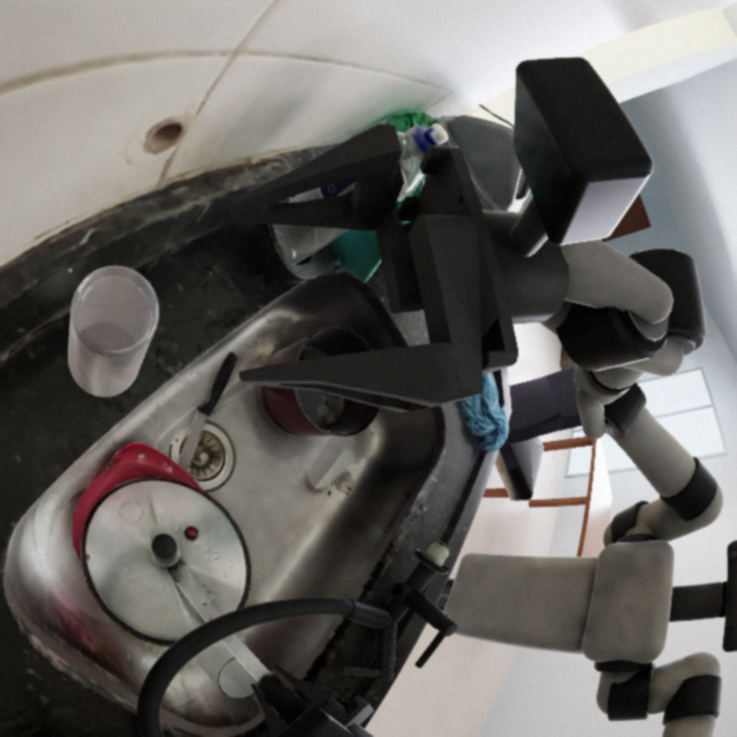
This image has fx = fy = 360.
The spot at pixel (257, 255) is at a depth of 34.2 cm.
distance from the red plate at pixel (147, 465) to the drinking cup at pixel (104, 366) is roughly 26.8 cm
Between the pressure cooker lid at pixel (181, 563) and the drinking cup at pixel (104, 366), the one closer to the camera is the drinking cup.
For the spot at pixel (500, 265) versus the black handled knife at pixel (190, 446), closer to the camera is the spot at pixel (500, 265).
Of the red plate at pixel (147, 465) and the spot at pixel (387, 508), the more distant from the viewpoint is the spot at pixel (387, 508).
Seen from the camera, the spot at pixel (93, 228) lies at a depth of 17.4 cm.
Taking depth into account, the pressure cooker lid at pixel (181, 563) and the spot at pixel (408, 471) are 36.1 cm apart.
Ranking the spot at pixel (473, 479) and the spot at pixel (159, 630) by depth, the farther comes out as the spot at pixel (473, 479).
